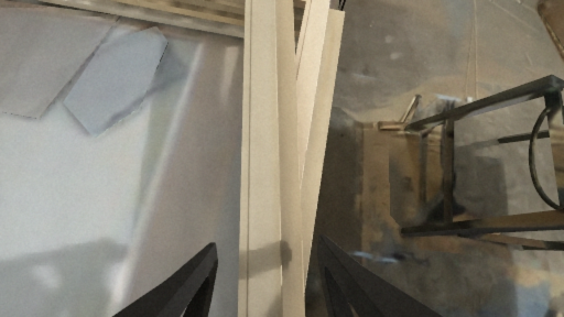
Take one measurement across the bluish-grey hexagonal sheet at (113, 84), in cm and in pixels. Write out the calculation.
Real span ≈ 13.8 cm
Edges: (85, 127), (154, 26)
Span in pixels = sqrt((154 - 85)^2 + (127 - 26)^2) = 122 px
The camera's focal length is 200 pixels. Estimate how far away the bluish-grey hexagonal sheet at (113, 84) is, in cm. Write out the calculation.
Depth = focal length * real span / span in pixels = 200 * 13.8 / 122 = 22.6 cm
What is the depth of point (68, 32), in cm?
23.1
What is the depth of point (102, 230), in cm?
18.2
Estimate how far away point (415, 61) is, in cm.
126.6
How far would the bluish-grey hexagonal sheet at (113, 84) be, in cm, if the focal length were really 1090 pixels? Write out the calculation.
Depth = focal length * real span / span in pixels = 1090 * 13.8 / 122 = 123.3 cm
